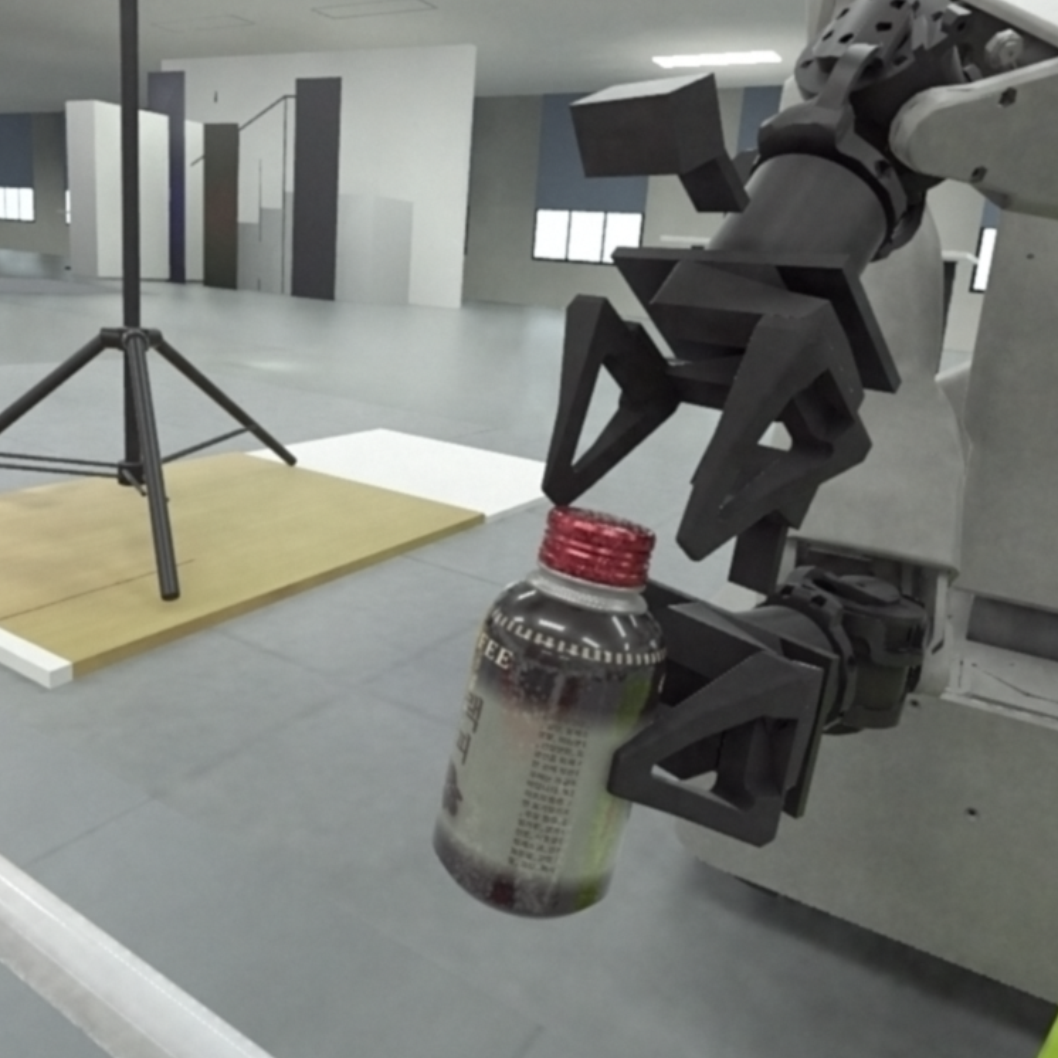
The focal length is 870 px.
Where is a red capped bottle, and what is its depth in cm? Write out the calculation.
Pixel: (511, 799)
Edges: (509, 914), (589, 581)
Apparent size = sqrt((589 - 509)^2 + (914 - 581)^2) = 342 px
Actual size: about 10.8 cm
Depth = focal length * actual size / apparent size = 870 * 10.8 / 342 = 27.5 cm
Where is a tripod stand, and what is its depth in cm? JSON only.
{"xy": [145, 448], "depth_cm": 126.1}
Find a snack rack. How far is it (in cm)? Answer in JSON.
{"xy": [182, 1040], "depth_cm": 13.3}
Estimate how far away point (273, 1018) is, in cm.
57.5
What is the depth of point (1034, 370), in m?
0.61
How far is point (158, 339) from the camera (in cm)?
144.8
